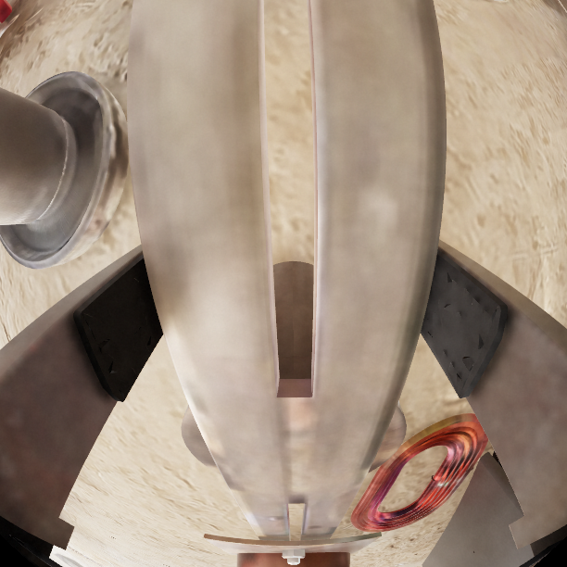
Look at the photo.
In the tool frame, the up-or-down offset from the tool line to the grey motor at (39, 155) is 6 centimetres up.
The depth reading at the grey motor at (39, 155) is 14 centimetres.
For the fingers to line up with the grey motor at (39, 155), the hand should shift 20 centimetres to the left.
